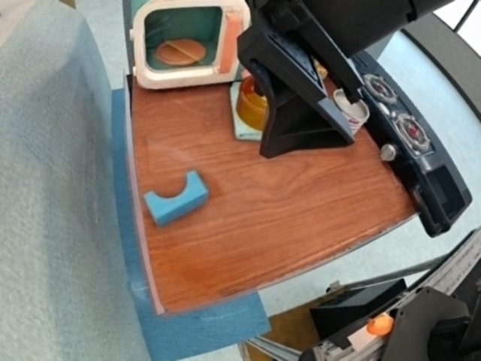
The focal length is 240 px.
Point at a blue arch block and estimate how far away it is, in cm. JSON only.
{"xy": [193, 183], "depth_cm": 25.3}
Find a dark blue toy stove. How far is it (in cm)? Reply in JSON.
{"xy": [451, 192], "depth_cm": 35.2}
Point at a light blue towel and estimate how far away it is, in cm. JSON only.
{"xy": [246, 131], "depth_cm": 32.9}
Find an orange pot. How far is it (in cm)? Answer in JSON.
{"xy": [256, 116], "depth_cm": 31.1}
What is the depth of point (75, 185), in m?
0.263
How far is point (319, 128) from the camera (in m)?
0.147
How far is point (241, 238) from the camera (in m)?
0.265
